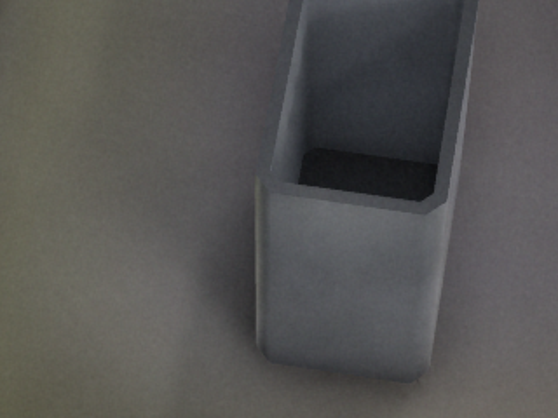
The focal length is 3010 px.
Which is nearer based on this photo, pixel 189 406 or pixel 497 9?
pixel 189 406

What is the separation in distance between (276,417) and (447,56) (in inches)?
2.17

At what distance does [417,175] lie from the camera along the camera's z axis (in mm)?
433

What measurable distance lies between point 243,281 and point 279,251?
36mm

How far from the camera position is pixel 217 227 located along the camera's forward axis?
0.432 metres

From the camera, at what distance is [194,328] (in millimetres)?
424

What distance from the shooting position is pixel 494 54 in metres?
0.447

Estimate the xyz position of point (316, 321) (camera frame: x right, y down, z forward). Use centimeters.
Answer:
(0.5, 1.5, 40.7)

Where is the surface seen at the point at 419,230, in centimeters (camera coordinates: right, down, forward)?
(1.8, 0.3, 38.1)

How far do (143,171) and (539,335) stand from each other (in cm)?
6.2

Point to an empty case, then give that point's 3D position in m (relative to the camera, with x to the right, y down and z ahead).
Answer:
(377, 77), at (0.014, -0.018, 0.417)

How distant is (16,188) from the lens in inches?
17.13

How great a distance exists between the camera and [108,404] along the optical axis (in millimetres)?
418

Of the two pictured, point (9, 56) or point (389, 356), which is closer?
point (389, 356)

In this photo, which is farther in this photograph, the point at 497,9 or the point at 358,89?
the point at 497,9

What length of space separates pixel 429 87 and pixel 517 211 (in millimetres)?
27

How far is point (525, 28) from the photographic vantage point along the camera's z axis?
0.449 m

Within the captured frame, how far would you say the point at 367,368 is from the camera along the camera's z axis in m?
0.417
